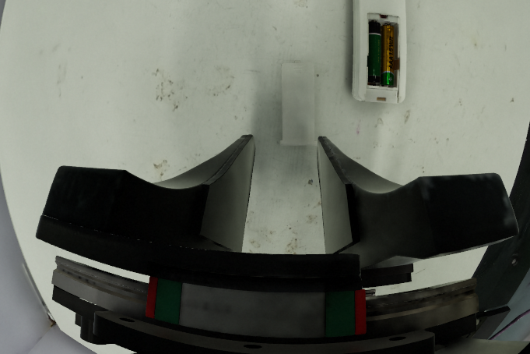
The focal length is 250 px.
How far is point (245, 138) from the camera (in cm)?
14.1
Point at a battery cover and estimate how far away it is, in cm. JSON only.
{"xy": [303, 125], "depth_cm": 18.6}
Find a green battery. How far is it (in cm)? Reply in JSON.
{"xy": [371, 59], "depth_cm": 15.7}
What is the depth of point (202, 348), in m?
0.023
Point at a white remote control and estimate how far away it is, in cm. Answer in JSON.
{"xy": [386, 8], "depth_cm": 14.6}
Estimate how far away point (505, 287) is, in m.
0.210
